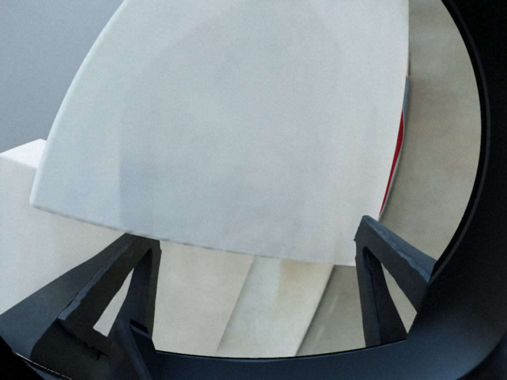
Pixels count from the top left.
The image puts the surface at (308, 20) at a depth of 9 cm.
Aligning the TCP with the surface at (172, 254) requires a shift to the left.
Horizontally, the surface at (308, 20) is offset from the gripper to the right.
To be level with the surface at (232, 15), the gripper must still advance 1 cm.
